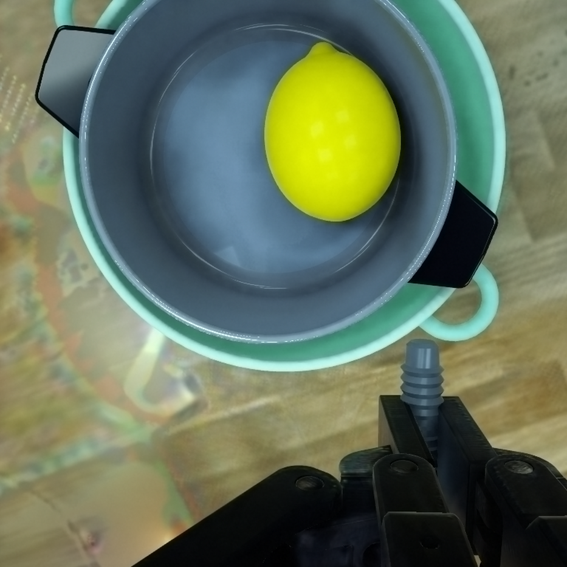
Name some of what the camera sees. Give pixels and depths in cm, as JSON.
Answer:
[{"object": "yellow lemon", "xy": [323, 94], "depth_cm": 20.9}]

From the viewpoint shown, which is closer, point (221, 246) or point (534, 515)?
point (534, 515)

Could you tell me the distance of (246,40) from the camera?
9.91 inches

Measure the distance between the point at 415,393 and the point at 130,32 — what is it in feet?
0.469

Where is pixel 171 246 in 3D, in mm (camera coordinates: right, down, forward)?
(-47, -16, 264)

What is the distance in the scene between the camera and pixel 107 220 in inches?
8.49

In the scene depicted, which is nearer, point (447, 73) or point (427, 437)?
point (427, 437)

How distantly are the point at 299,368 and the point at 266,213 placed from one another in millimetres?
70

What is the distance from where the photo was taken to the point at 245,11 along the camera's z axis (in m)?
0.240

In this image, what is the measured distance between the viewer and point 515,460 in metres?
0.121

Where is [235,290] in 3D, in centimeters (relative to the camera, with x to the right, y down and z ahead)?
(-2.0, 0.3, 26.5)

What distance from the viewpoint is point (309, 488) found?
0.112m

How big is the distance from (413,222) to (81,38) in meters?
0.130

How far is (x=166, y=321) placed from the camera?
23.3 centimetres

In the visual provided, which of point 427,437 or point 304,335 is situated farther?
point 304,335

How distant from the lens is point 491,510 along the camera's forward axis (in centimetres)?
11.8

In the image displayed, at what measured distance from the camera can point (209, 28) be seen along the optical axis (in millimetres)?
245

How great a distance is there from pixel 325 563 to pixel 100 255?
5.86 inches
